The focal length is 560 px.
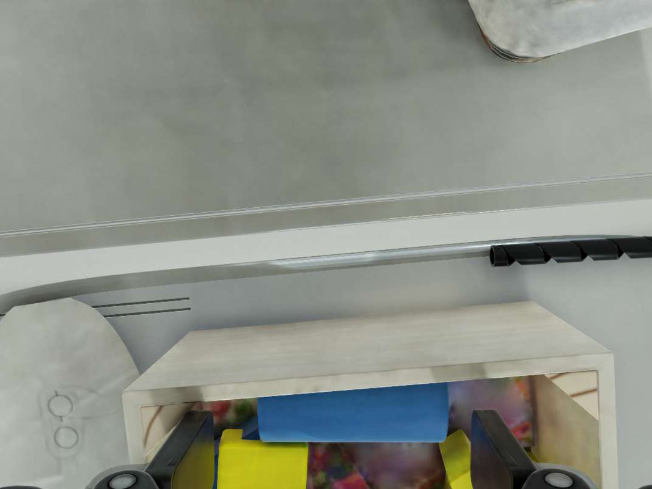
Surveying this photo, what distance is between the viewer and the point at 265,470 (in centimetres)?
18.5

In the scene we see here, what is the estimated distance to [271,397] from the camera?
17.5 centimetres

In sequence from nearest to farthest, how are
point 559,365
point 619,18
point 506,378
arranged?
1. point 619,18
2. point 559,365
3. point 506,378

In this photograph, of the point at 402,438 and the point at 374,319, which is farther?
the point at 374,319

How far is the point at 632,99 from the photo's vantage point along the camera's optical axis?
0.666 feet

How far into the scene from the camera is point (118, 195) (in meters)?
0.21

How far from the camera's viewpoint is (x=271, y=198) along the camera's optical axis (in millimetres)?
212

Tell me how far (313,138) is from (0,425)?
0.512ft

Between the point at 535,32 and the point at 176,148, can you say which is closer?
the point at 535,32

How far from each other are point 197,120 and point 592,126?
0.15 m

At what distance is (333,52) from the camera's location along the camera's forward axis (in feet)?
0.68

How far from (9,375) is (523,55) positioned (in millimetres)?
203

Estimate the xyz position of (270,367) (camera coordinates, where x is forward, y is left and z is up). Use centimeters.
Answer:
(15.9, 1.6, -3.5)

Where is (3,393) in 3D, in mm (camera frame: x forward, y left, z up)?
(205, 117, -54)

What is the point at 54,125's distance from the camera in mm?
213

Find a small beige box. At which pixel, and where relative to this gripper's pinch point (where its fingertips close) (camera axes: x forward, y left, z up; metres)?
(435, 334), offset (0.013, -0.030, 0.026)

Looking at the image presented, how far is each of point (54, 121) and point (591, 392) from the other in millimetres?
204

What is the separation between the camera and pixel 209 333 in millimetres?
208
